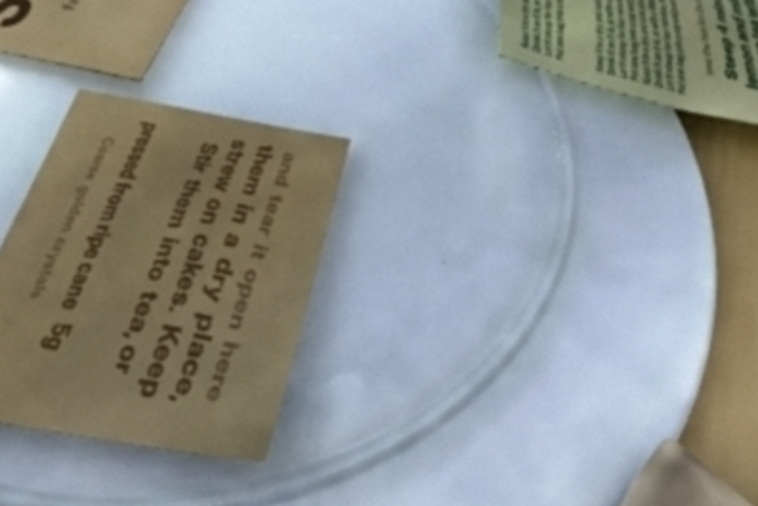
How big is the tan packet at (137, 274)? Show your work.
Actual span ≈ 4.5 cm
Opposite edges: (0, 249), (307, 307)
Span in the image = √((307 − 0)² + (307 − 249)²) = 312 px
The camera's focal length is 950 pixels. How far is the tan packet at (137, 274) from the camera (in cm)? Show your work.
Distance from the camera = focal length × actual span / span in the image = 950 × 4.5 / 312 = 13.7 cm
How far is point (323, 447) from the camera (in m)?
0.13
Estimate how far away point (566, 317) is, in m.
0.14
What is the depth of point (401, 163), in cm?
15.6
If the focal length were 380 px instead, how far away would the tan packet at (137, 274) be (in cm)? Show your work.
Distance from the camera = focal length × actual span / span in the image = 380 × 4.5 / 312 = 5.5 cm
